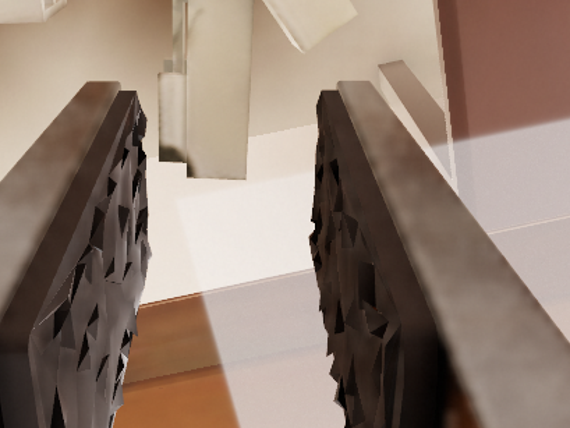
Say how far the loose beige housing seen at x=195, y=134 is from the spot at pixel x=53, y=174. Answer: approximately 1.3 inches
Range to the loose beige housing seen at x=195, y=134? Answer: approximately 3.7 inches
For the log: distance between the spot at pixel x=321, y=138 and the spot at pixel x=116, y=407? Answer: approximately 1.4 inches
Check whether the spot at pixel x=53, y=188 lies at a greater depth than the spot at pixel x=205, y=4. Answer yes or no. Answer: no
